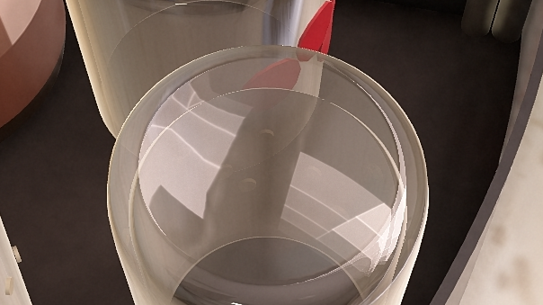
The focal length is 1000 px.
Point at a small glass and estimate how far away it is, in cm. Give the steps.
Location: (288, 156)
Endpoints: (107, 184), (427, 184)
Size in the image = 427 - 107 = 320 px
True size ≈ 4.4 cm
Distance = focal length · true size / size in the image = 1000 · 4.4 / 320 = 13.8 cm
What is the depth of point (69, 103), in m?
0.223
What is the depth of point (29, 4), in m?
0.187
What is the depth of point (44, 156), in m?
0.215
